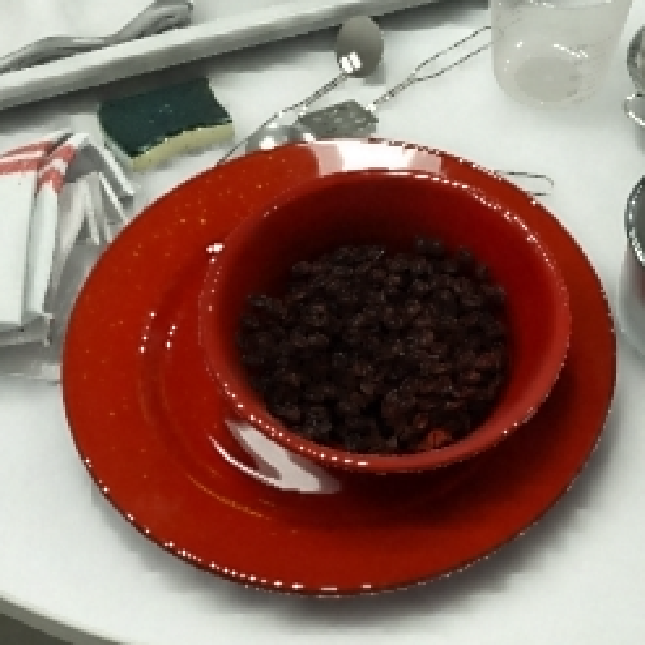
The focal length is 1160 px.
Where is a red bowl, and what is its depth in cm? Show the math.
Pixel: (257, 254)
Endpoints: (198, 319), (568, 319)
Size in pixels = 568 - 198 = 370 px
Physical size ~ 16.1 cm
Distance from the camera = focal length * physical size / size in pixels = 1160 * 16.1 / 370 = 50.5 cm
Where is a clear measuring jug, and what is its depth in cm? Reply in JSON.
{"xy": [541, 45], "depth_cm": 61.4}
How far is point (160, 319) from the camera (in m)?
0.570
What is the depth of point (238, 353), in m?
0.525
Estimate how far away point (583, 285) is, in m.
0.559
